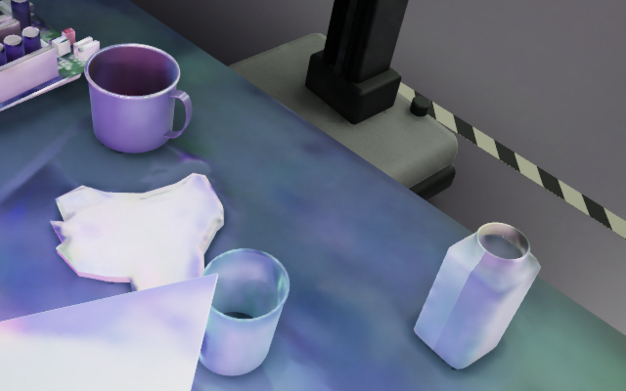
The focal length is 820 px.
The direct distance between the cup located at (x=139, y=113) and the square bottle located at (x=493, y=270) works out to 0.33m.
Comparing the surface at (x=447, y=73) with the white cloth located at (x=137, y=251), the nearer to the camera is the white cloth located at (x=137, y=251).
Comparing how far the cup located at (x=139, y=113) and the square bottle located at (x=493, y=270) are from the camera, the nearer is the square bottle.
